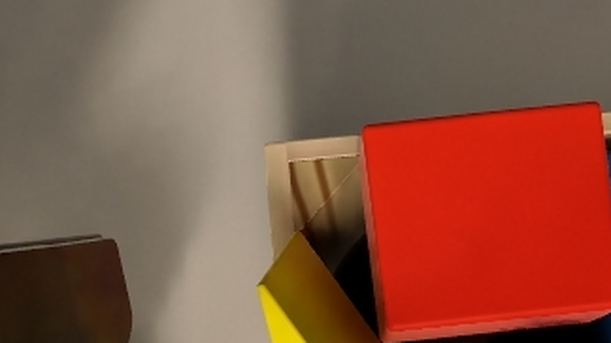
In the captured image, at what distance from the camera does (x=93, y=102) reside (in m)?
0.306

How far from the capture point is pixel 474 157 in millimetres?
199

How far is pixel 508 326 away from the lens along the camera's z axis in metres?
0.212

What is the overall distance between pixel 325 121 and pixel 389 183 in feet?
0.333

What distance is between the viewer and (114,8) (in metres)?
0.315

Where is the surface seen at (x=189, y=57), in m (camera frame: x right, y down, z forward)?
(-0.028, -0.028, 0.308)

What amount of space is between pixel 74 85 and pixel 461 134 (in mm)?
136

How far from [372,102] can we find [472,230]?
0.349ft

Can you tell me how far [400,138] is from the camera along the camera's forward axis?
0.655ft

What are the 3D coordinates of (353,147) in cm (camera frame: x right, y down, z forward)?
(0.9, -0.4, 22.9)

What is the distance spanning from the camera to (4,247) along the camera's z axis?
0.090 metres

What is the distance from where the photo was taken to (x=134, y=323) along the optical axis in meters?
0.284

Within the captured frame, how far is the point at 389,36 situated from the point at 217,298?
77 millimetres

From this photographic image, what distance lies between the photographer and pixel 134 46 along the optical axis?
12.22 inches

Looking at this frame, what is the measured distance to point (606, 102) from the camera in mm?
295

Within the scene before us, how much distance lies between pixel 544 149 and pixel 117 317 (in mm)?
100

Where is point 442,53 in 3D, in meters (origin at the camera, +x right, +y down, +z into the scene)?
(0.033, -0.029, 0.303)
